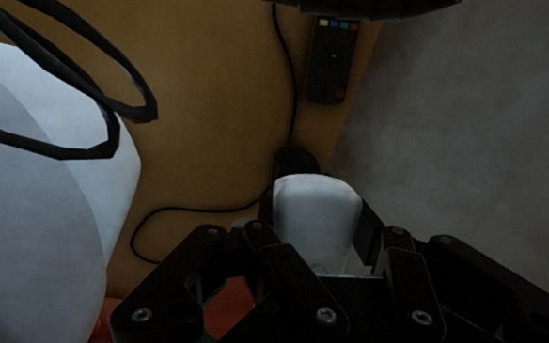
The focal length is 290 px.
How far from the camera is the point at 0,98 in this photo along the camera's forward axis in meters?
0.133

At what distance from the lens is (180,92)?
1.198ft

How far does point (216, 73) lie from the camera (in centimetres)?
36.4

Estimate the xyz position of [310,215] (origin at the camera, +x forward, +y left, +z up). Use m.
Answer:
(0.145, -0.017, -0.025)

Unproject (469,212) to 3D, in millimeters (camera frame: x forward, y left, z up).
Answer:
(231, -152, -37)

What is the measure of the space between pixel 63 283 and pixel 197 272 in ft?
0.261

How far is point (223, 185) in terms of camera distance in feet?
1.334

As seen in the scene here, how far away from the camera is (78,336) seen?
127mm

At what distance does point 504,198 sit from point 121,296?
51.0 centimetres

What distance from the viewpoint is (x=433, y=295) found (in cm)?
8.2

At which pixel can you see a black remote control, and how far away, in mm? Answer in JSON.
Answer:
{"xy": [321, 59], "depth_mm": 351}

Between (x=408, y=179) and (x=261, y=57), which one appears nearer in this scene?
(x=408, y=179)

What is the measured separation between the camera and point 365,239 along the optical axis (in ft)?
0.467

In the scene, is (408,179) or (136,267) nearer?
(408,179)

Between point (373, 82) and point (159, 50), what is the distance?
290 mm

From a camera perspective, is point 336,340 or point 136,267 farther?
point 136,267

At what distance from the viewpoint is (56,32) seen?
33.2 centimetres

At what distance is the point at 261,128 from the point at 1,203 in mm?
300
